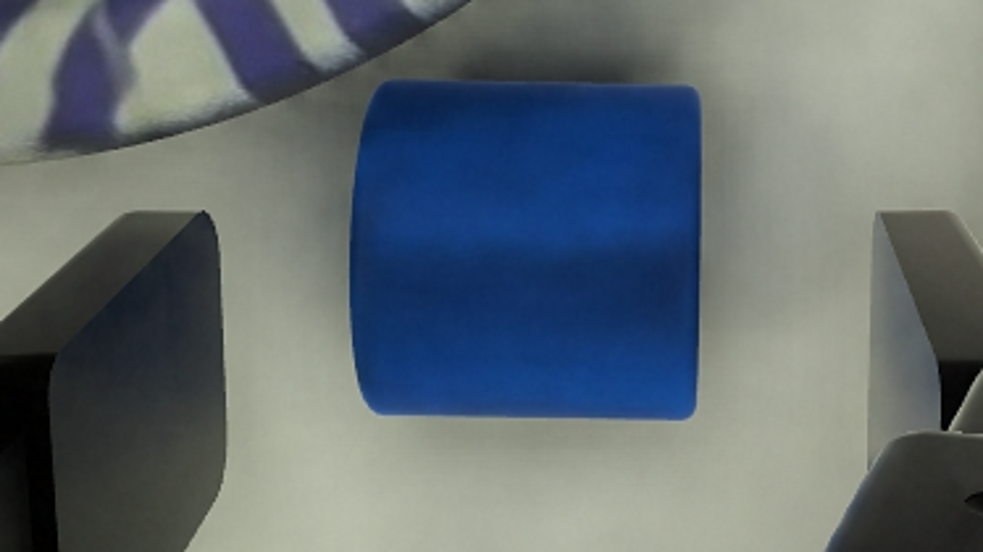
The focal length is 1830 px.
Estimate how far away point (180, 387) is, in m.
0.126
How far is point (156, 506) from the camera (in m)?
0.120
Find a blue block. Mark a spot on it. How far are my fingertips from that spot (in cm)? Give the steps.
Where the fingertips would meet: at (541, 320), depth ≈ 14.0 cm
Blue block: at (469, 240), depth ≈ 14.4 cm
Forward = object depth - fingertip depth = 14.4 - 14.0 = 0.4 cm
Right of the fingertips ≈ -0.6 cm
Down from the fingertips ≈ -0.6 cm
Total distance = sqrt(forward^2 + right^2 + down^2) = sqrt(0.4^2 + (-0.6)^2 + (-0.6)^2) = 0.9 cm
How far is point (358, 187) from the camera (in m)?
0.145
